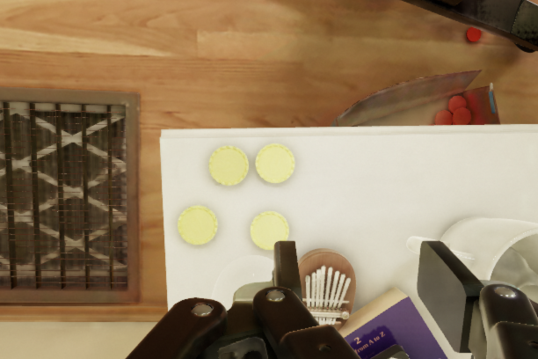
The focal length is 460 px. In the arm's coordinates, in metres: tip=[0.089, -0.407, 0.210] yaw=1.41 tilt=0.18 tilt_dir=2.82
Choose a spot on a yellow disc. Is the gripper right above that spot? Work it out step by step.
Yellow disc: at (193, 229)
Going straight down, the gripper lands at: (297, 198)
Offset right in the image ~ -0.084 m
Offset up in the image ~ -0.024 m
Image right, in the arm's axes = (cos(yaw), sin(yaw)) = (cos(1.41), sin(1.41)) = (0.160, 0.987)
Image up, in the arm's axes = (-sin(yaw), cos(yaw)) = (-0.987, 0.160)
Move = offset right * image right + offset up * image up = -0.084 * (0.160, 0.987) + (-0.024) * (-0.987, 0.160) = (0.010, -0.087) m
New position = tip + move = (0.089, -0.407) + (0.010, -0.087) = (0.099, -0.494) m
Length of the move = sqrt(0.010**2 + (-0.087)**2) = 0.088 m
Lined up (within 0.02 m)? 0.088 >= 0.02, so no
